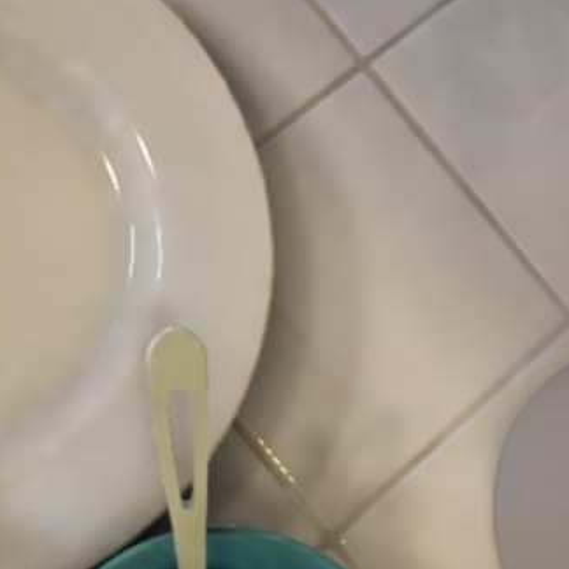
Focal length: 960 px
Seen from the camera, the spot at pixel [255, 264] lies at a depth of 29 centimeters.
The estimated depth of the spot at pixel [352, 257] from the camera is 32 centimeters.
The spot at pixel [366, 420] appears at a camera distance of 31 centimeters.
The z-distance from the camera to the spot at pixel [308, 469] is 30 centimeters.
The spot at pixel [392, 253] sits 32 centimeters from the camera.
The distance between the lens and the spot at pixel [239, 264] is 29 centimeters.
